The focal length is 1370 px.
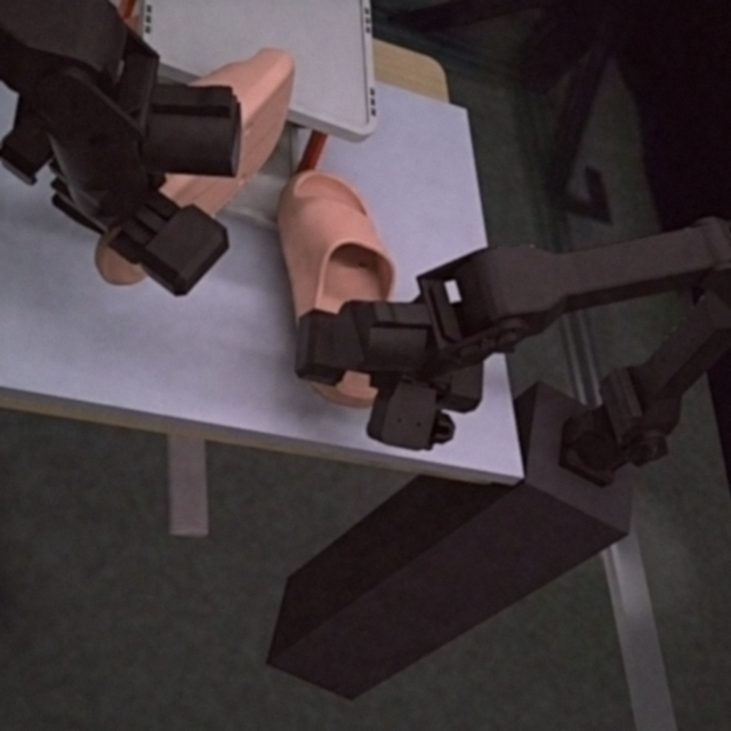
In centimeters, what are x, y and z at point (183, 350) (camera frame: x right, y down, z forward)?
(-17.4, -1.5, 131.0)

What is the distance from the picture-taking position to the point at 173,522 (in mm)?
1928

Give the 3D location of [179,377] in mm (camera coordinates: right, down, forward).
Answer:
(-175, 11, 1292)

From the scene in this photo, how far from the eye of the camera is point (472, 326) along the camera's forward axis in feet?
3.597

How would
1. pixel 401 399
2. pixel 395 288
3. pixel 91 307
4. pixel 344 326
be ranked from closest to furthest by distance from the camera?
1. pixel 344 326
2. pixel 401 399
3. pixel 91 307
4. pixel 395 288

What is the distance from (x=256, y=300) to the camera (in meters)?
1.385

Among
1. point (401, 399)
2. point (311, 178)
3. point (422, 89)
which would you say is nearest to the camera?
point (401, 399)

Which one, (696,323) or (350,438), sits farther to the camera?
(350,438)

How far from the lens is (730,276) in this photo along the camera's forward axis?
1.128 metres

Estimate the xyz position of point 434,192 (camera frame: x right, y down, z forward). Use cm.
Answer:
(8.1, -20.2, 160.2)

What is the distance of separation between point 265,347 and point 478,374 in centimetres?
22.2

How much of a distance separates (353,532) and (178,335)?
605 millimetres

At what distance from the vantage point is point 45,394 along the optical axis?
1212 millimetres

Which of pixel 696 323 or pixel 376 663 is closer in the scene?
pixel 696 323

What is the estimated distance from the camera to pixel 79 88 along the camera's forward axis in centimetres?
86.5

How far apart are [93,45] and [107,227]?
0.178 m

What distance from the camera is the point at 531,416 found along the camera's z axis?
4.968ft

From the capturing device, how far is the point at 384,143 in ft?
5.245

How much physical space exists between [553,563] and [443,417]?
0.422 m

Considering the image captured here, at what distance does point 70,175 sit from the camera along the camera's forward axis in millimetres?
963

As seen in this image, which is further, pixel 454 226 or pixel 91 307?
pixel 454 226

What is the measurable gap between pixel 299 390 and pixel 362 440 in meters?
0.080

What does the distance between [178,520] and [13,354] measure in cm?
75.5
